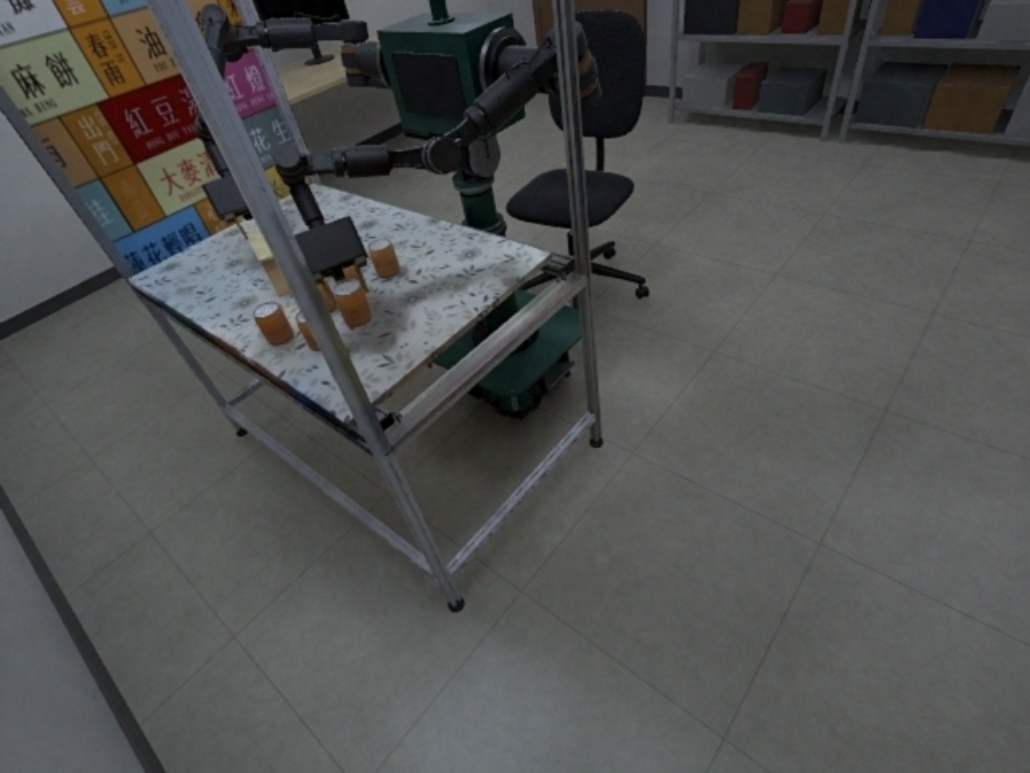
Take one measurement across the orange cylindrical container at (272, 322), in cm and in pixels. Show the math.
Physical size ~ 10.3 cm
Opposite edges: (262, 304), (284, 344)
Size in pixels = sqrt((284 - 262)**2 + (344 - 304)**2) = 46 px
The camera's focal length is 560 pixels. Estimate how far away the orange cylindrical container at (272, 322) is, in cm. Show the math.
Distance = focal length * physical size / size in pixels = 560 * 10.3 / 46 = 125.4 cm
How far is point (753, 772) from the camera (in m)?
1.218
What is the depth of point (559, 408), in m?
2.090
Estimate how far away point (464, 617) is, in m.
1.565
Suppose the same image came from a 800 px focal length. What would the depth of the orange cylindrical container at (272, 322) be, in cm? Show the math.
Distance = focal length * physical size / size in pixels = 800 * 10.3 / 46 = 179.1 cm
